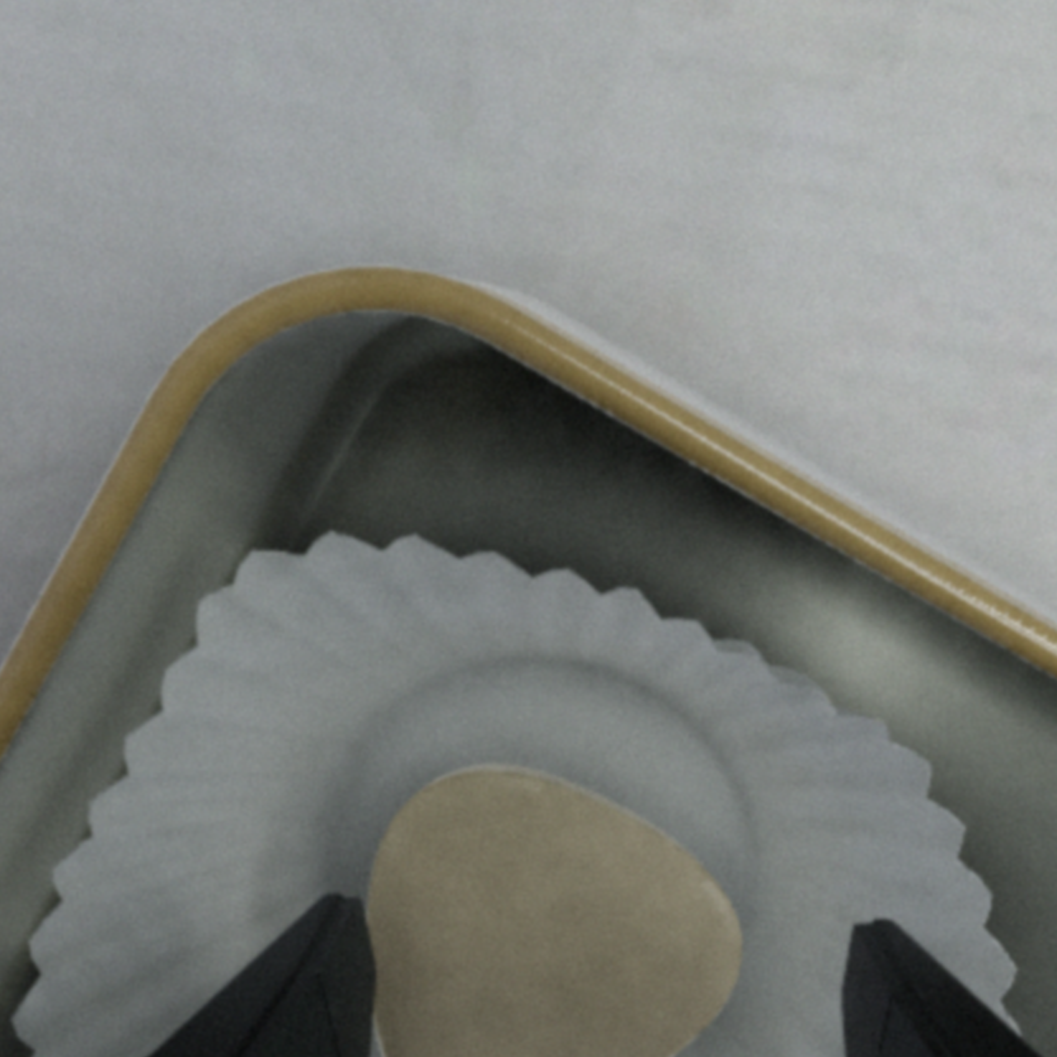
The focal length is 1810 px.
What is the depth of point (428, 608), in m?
0.15
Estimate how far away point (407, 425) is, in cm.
17.2
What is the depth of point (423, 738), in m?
0.17
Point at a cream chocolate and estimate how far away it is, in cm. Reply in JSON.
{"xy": [593, 959], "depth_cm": 15.7}
